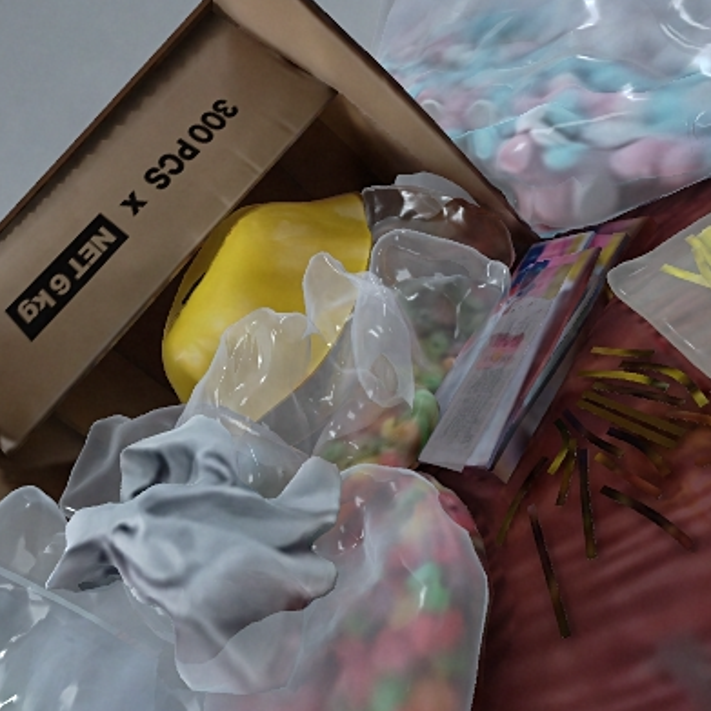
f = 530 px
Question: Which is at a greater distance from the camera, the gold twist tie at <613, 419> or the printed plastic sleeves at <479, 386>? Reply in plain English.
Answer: The printed plastic sleeves lies farther out.

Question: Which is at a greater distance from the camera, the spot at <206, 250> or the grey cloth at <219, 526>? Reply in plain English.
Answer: The spot at <206, 250> lies farther out.

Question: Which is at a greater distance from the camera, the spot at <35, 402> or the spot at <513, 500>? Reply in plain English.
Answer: The spot at <35, 402> lies farther out.

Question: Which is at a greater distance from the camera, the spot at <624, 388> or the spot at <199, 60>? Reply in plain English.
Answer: The spot at <199, 60> lies farther out.

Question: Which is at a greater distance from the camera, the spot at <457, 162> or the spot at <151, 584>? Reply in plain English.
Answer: The spot at <457, 162> lies farther out.

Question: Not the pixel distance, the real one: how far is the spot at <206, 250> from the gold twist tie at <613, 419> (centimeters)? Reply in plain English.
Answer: Estimated: 38.5 cm.

